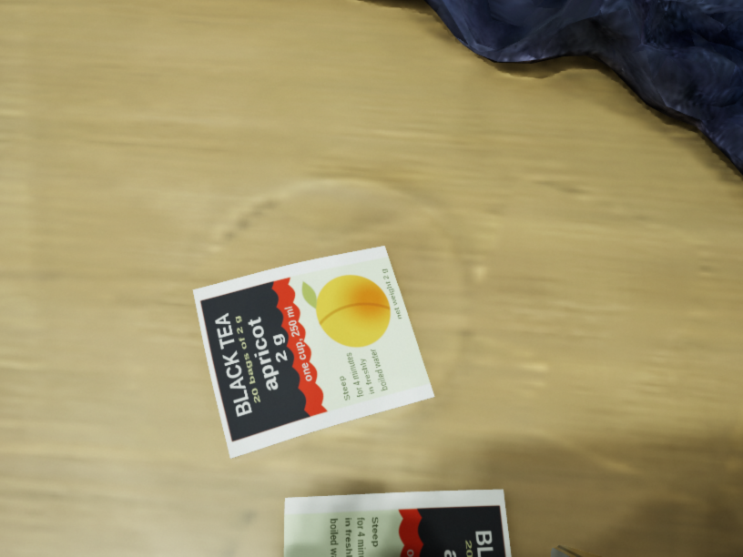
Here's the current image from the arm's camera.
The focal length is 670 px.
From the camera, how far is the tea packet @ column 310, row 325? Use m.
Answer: The tea packet @ column 310, row 325 sits about 0.216 m away.
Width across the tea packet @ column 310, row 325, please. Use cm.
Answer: The tea packet @ column 310, row 325: about 6.6 cm.
